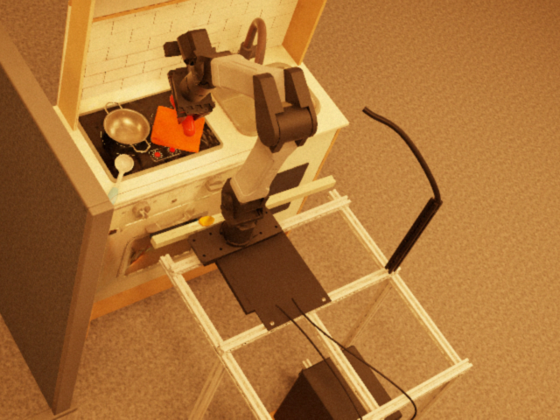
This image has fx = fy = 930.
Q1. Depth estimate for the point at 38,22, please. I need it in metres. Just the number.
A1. 3.04

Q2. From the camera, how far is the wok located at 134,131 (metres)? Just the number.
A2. 2.04

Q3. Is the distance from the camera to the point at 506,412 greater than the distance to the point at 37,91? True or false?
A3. true

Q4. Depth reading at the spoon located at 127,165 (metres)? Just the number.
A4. 1.98

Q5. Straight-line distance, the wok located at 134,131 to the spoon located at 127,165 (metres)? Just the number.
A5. 0.10

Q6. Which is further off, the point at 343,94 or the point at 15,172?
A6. point at 343,94

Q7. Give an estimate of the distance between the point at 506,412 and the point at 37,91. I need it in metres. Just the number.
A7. 1.63

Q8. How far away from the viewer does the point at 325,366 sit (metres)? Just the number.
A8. 2.17

